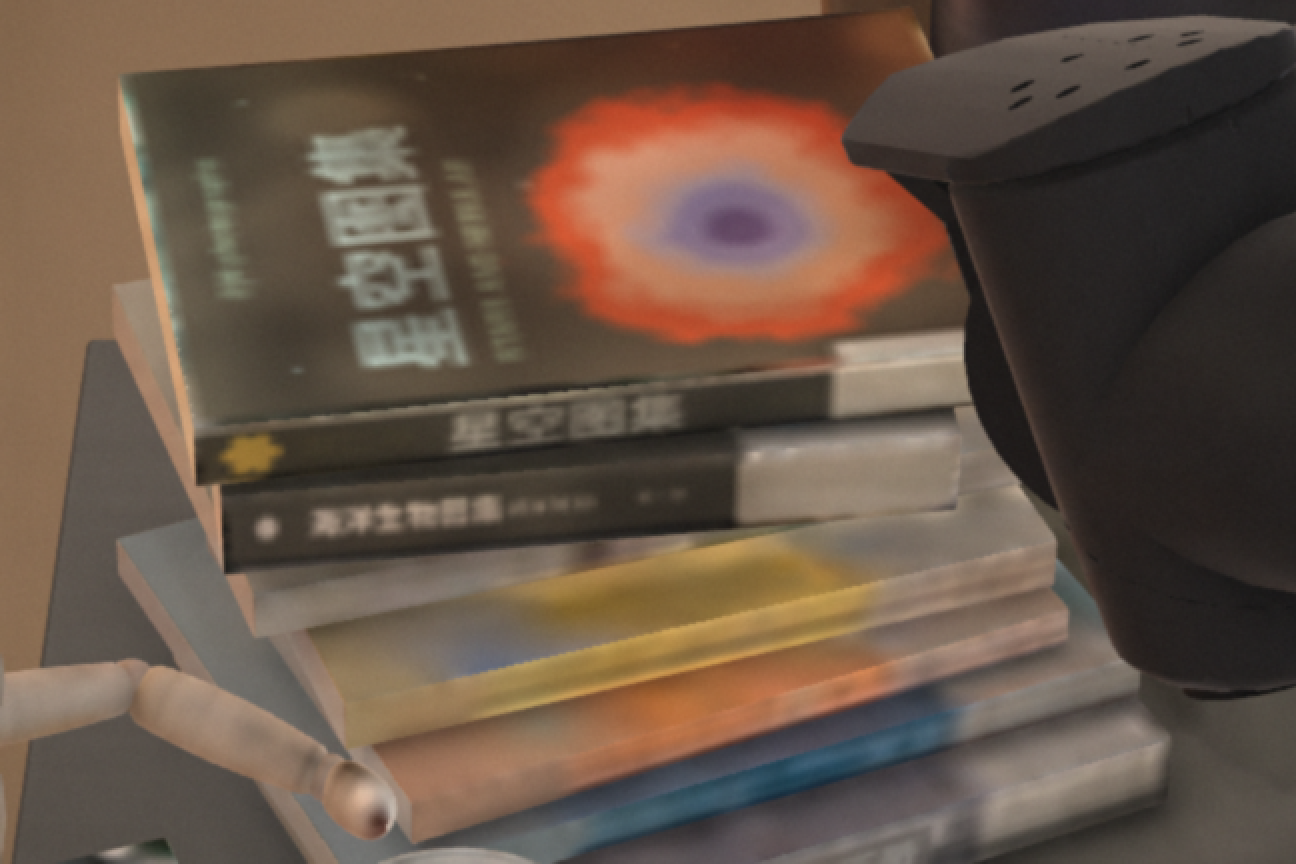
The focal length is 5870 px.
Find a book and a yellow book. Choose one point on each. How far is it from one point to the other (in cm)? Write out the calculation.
Book: pixel (583, 755), depth ~ 161.0 cm
Yellow book: pixel (571, 619), depth ~ 162.8 cm
Difference in the image plane ~ 3.7 cm
Depth difference = 162.8 - 161.0 = 1.8 cm
Distance = sqrt(difference in the image plane**2 + depth difference**2) = sqrt(3.7**2 + 1.8**2) = 4.1 cm
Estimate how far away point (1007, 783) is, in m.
1.653
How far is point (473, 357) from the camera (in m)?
1.581
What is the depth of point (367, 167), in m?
1.648
